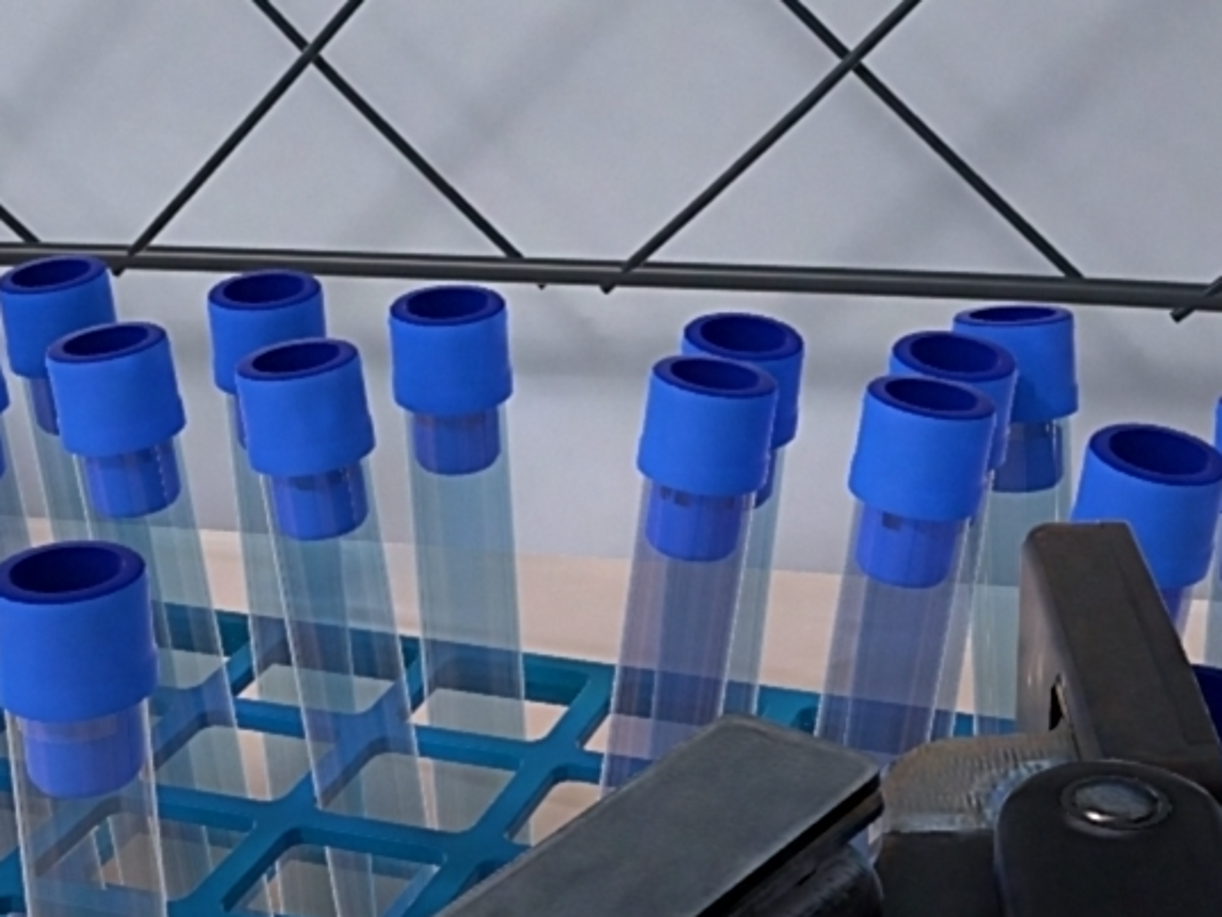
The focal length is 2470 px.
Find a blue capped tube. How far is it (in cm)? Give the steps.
Pixel: (432, 368)
Endpoints: (446, 285), (474, 731)
Size in pixels = sqrt((474 - 446)**2 + (731 - 285)**2) = 447 px
Physical size ~ 5.2 cm
Depth = focal length * physical size / size in pixels = 2470 * 5.2 / 447 = 28.7 cm
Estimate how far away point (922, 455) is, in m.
0.240
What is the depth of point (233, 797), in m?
0.274
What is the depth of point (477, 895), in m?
0.110
